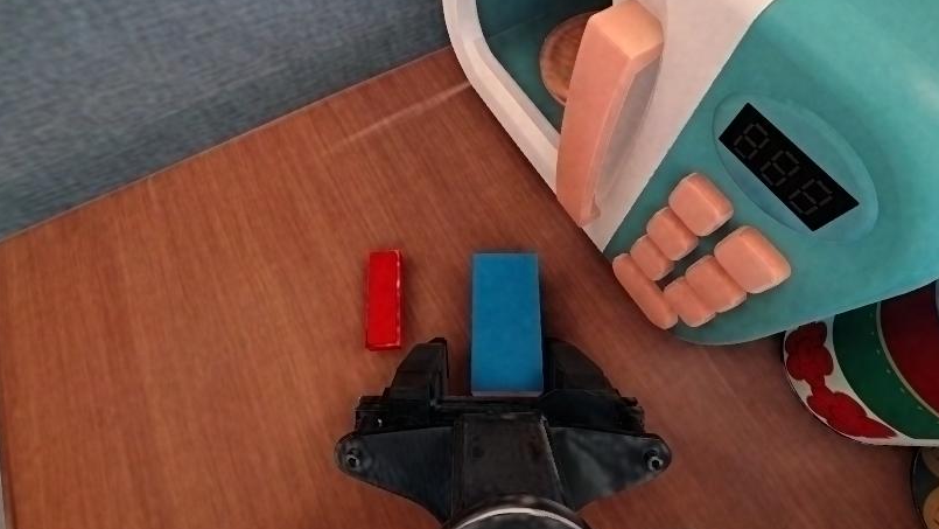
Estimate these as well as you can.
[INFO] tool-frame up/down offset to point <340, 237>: 5 centimetres up
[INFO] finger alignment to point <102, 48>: 21 centimetres to the left / 15 centimetres up
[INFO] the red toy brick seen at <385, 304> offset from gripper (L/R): 5 centimetres to the left
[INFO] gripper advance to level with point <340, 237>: 5 centimetres
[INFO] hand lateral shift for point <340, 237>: 8 centimetres to the left
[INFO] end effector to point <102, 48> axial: 6 centimetres
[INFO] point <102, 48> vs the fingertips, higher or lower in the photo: higher
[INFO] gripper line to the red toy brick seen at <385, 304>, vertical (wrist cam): 2 centimetres up
